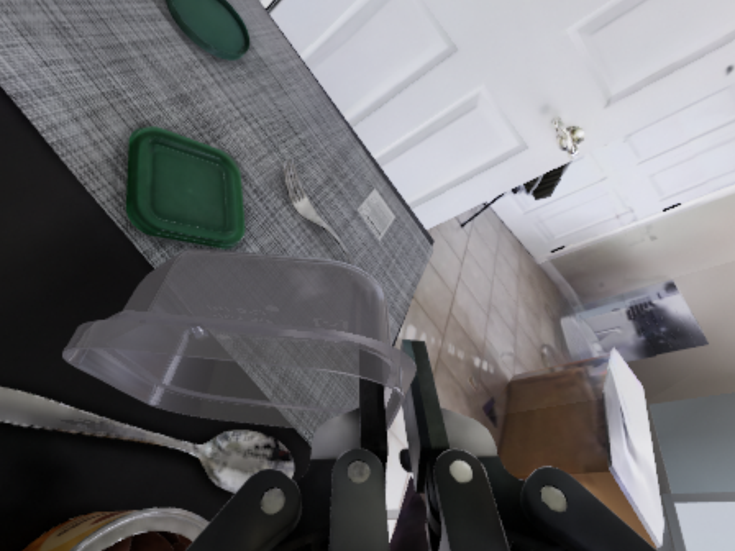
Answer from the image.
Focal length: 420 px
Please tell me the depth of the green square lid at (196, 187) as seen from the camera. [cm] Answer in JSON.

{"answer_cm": 30.5}

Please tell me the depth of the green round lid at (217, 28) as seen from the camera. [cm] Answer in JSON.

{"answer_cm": 38.5}

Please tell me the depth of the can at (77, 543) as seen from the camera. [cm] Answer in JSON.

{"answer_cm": 15.4}

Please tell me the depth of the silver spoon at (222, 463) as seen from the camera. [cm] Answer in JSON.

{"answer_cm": 26.3}

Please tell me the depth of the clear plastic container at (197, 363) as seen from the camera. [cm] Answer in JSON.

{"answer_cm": 16.9}

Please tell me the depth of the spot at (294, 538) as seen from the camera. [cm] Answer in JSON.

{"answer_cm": 9.4}

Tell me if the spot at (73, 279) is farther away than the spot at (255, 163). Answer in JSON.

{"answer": false}

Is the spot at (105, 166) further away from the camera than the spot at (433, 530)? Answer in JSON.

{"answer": true}

